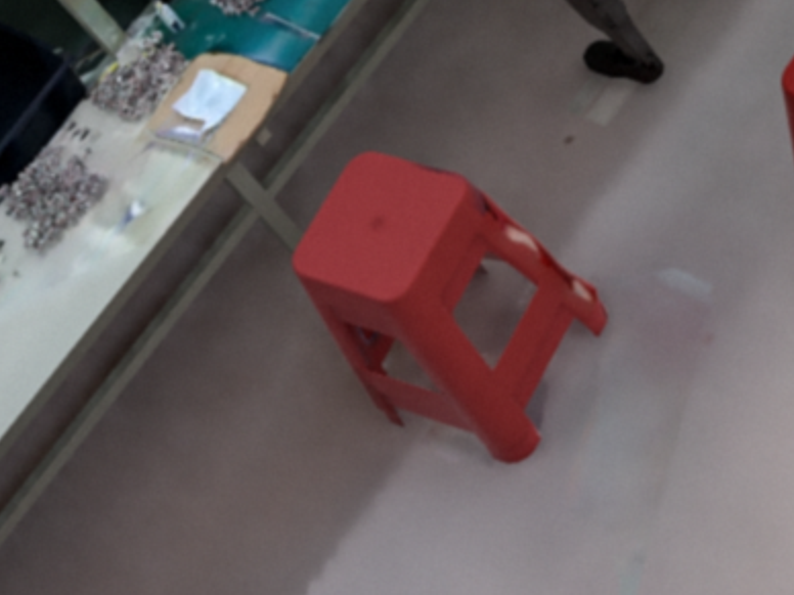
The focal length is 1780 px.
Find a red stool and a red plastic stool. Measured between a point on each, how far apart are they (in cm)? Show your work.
Red stool: pixel (381, 211), depth: about 328.3 cm
Red plastic stool: pixel (526, 391), depth: about 351.4 cm
Gap in the image plane: about 42.5 cm
Depth gap = 351.4 - 328.3 = 23.1 cm
Total distance = sqrt(gap in the image plane^2 + depth gap^2) = sqrt(42.5^2 + 23.1^2) = 48.4 cm
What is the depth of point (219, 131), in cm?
325.6
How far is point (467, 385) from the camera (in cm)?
337.6
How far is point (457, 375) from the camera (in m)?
3.349
